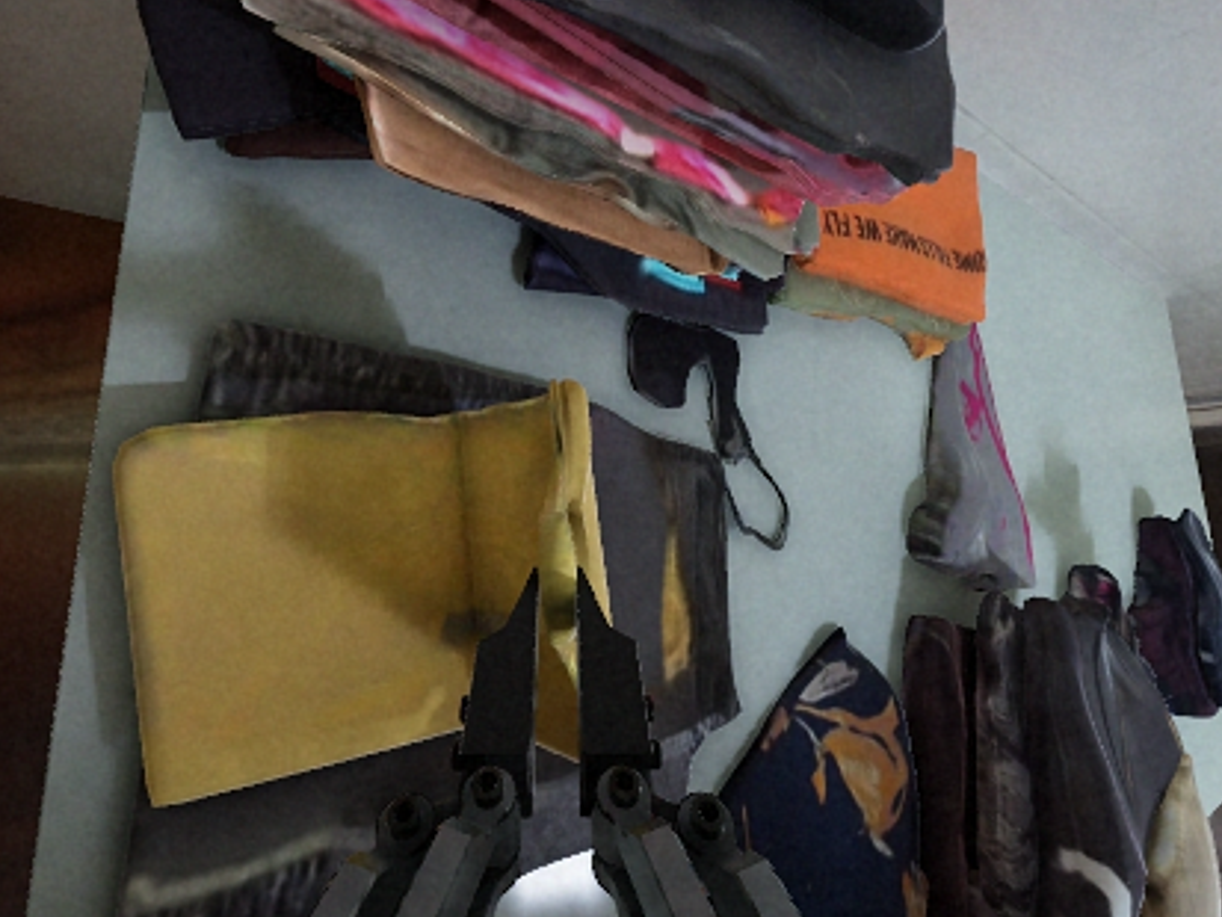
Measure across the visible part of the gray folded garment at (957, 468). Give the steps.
Real size ≈ 23.6 cm
Edge pixels: (941, 352), (975, 588)
Size in pixels = √((975 − 941)² + (588 − 352)²) = 238 px
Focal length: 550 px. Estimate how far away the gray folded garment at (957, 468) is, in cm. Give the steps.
Distance from the camera = focal length × real size ÷ size in pixels = 550 × 23.6 ÷ 238 = 54.5 cm
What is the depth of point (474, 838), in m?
0.079
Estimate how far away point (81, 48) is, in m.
0.534
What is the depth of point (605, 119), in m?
0.239
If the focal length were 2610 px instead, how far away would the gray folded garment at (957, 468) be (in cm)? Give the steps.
Distance from the camera = focal length × real size ÷ size in pixels = 2610 × 23.6 ÷ 238 = 258.8 cm
